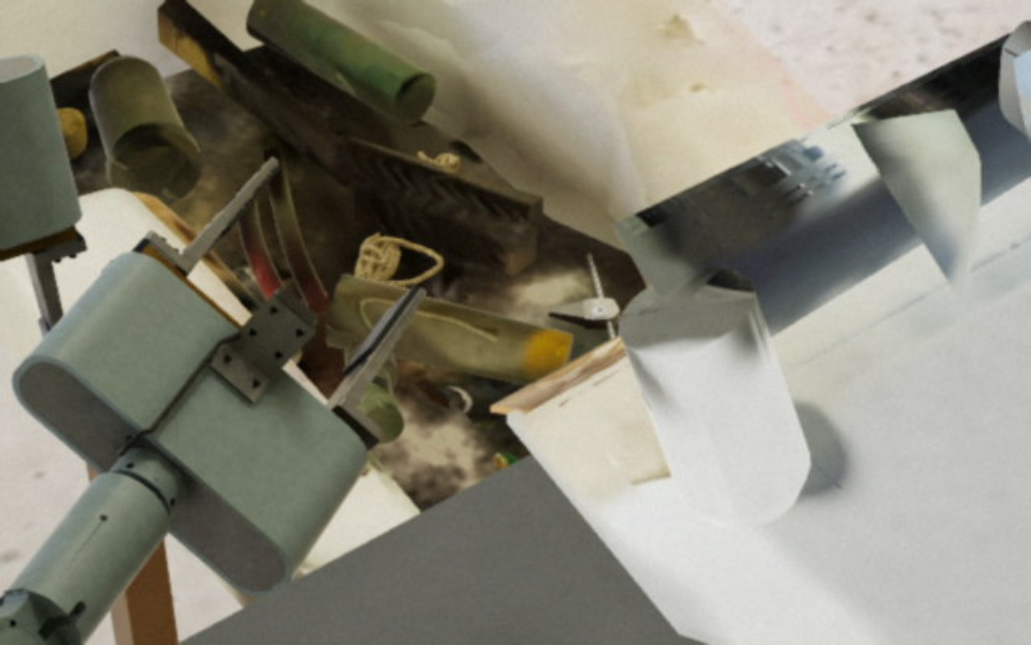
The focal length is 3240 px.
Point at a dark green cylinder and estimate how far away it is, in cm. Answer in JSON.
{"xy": [405, 99], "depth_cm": 195.9}
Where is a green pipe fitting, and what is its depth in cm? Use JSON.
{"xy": [126, 99], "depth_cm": 192.7}
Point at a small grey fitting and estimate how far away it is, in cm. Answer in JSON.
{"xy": [609, 316], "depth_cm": 186.3}
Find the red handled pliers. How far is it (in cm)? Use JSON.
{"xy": [285, 228], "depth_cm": 190.3}
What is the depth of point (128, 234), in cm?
183.3
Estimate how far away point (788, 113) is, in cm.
189.5
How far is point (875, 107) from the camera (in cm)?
134.1
